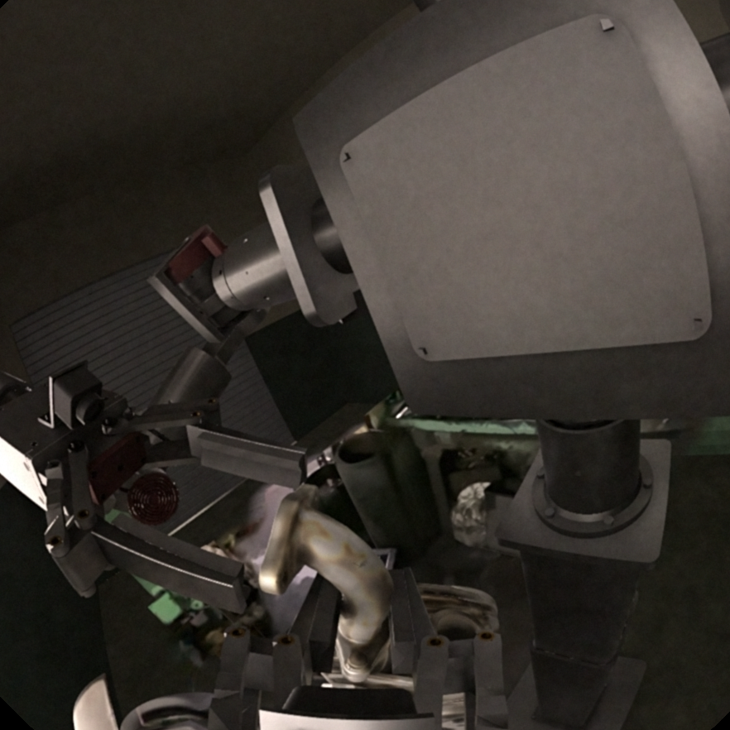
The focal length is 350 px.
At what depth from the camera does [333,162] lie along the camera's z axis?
230 mm

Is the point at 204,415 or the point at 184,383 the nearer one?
the point at 204,415

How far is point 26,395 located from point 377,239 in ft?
0.91

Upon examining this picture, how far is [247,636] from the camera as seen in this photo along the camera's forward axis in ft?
0.31

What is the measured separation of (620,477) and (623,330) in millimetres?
163

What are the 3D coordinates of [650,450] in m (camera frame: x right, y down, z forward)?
(0.318, 0.099, 0.290)

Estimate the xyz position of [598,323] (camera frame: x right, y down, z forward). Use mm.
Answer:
(127, -22, 160)

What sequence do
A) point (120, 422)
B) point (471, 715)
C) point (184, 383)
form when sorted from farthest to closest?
point (184, 383) > point (120, 422) > point (471, 715)

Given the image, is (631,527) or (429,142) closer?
(429,142)

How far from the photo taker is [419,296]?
0.24m

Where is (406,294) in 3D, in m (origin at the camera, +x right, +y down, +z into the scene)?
(0.030, -0.050, 0.243)

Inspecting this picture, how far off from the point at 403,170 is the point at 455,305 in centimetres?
9.4

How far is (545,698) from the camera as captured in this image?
486 millimetres

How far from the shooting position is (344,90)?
190mm

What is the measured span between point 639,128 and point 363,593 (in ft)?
0.79

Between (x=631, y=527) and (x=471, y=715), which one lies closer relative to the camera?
(x=471, y=715)

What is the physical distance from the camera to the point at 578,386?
0.620ft

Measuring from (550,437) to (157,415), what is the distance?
0.29 meters

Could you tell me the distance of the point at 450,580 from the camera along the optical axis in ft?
4.51

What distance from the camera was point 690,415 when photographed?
5.51 inches

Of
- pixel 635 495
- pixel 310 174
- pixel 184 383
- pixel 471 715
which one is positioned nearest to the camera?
pixel 471 715

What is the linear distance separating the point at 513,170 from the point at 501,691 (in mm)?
219

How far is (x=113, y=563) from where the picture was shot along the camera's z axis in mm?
104
